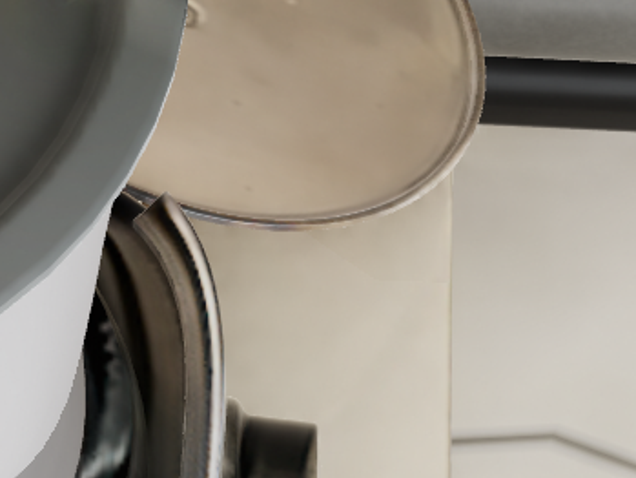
Is pixel (x=133, y=393) more than 200 cm from where the picture was taken? Answer yes or no.

no

Please determine how far apart pixel (x=183, y=245) and pixel (x=133, y=393) are. Measure in cm. Tell me briefly.

Straight-line distance, pixel (x=183, y=245) to pixel (x=133, y=393): 5.1 cm.

What distance separates pixel (x=183, y=245) from the camera in cm? Use a full sentence.

Seen from the camera, pixel (x=183, y=245) lies at a depth of 86.0 cm.

Estimate the camera's range to pixel (x=339, y=22). Measure in cm. Use a full sentence.

The distance from the camera to pixel (x=339, y=22) is 100.5 cm.

nearer the camera? pixel (x=593, y=79) or pixel (x=283, y=228)
Use a full sentence.

In the comparison between pixel (x=593, y=79) and pixel (x=283, y=228), the closer to the camera is pixel (x=283, y=228).

